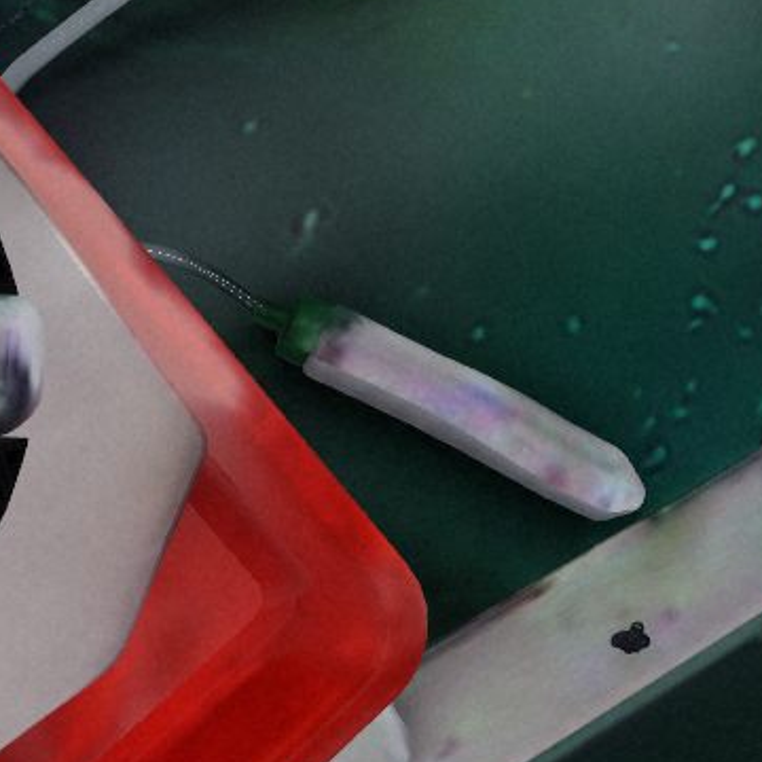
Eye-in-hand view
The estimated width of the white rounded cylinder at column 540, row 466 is 2.5 cm.
